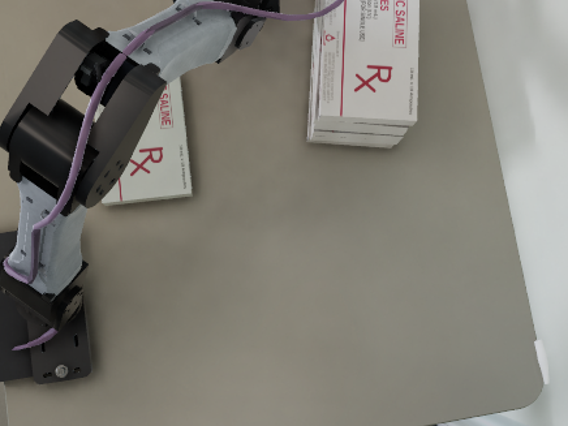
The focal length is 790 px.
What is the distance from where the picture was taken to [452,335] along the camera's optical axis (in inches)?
40.20

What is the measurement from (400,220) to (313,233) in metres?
0.116

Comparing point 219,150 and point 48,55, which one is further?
point 219,150

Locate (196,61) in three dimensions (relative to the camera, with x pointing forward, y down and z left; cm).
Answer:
(75.7, -14.5, 8.5)

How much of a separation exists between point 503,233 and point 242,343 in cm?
36.8

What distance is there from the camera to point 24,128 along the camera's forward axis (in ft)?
2.072

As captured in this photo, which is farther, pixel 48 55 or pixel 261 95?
pixel 261 95

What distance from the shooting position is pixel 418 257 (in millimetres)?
1032

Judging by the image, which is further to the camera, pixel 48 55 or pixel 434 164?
pixel 434 164

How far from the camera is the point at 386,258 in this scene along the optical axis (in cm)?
102.9

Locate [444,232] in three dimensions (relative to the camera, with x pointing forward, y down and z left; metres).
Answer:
(1.038, 0.025, -0.211)

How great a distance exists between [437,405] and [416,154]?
324 millimetres

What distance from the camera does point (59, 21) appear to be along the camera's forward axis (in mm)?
1045

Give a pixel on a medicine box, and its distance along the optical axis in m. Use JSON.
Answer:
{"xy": [382, 56], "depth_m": 0.918}

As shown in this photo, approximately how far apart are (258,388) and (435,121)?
419mm

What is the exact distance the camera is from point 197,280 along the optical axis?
1012 millimetres

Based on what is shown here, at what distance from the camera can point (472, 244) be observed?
103.8 cm

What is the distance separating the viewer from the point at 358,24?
922 mm
